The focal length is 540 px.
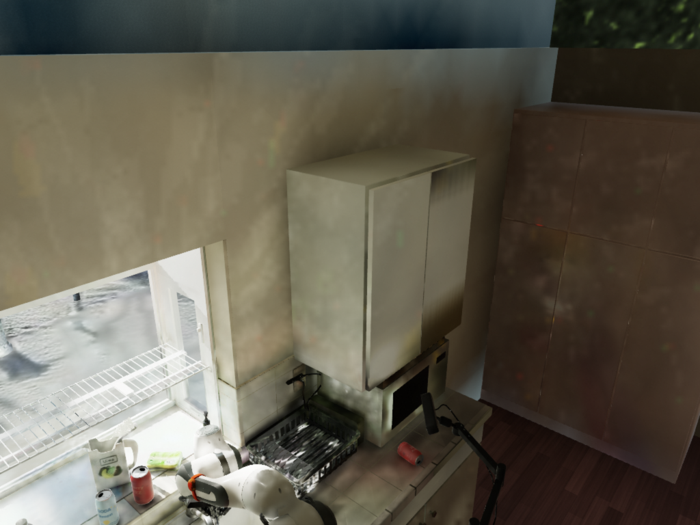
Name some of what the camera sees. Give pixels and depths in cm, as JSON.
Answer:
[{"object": "white jug", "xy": [101, 461], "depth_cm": 186.0}, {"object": "red can", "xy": [139, 486], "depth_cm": 180.7}, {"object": "drink can", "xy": [102, 504], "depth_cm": 170.9}, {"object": "black dish rack", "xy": [307, 476], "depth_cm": 195.1}]

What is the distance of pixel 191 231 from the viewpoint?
1685mm

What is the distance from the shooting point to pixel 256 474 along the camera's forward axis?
1.309 meters

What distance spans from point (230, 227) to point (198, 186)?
195 millimetres

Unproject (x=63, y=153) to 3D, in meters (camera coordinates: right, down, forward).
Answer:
(-0.710, -0.271, 1.337)

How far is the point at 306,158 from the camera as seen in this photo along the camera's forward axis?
6.537 feet

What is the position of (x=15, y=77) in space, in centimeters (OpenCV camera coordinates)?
(-75.6, -41.8, 121.6)

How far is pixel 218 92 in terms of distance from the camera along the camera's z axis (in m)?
1.633

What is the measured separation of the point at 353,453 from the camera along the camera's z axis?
7.146 feet

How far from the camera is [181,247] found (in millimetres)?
1670

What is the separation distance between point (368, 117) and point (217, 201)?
0.802 meters

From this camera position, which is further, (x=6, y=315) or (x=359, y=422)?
(x=359, y=422)

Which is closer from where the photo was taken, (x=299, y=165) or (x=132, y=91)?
(x=132, y=91)

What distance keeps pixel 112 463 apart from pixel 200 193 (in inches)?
39.63

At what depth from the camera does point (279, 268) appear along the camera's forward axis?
2032mm

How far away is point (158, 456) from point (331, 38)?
1.721 m

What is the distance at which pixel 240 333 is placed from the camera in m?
1.957

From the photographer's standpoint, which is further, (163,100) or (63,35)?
(163,100)
